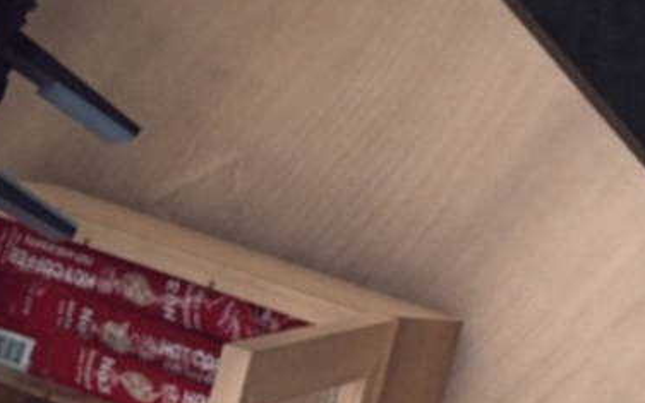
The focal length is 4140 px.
Seen from the camera, the red coffee sachet at column 64, row 348 lies at a depth of 6.0 feet.
The Euclidean distance from the point at column 477, row 33 to the red coffee sachet at column 64, row 348 measures 0.7 feet.
The picture puts the point at column 409, row 328 at a depth of 5.8 feet.
